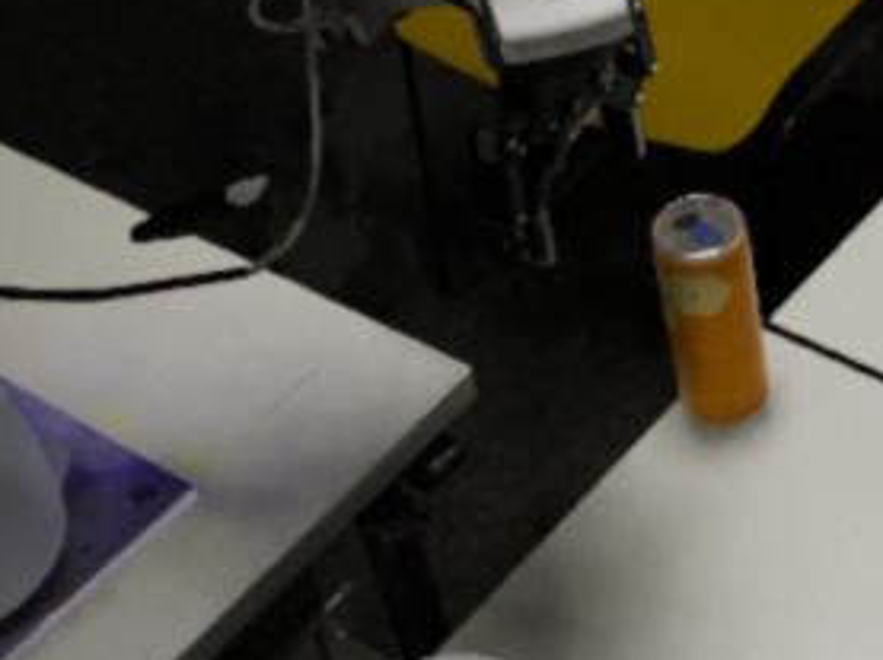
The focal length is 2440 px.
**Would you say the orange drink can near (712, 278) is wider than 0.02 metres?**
yes

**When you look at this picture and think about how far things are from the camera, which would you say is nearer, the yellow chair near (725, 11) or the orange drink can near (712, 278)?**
the orange drink can

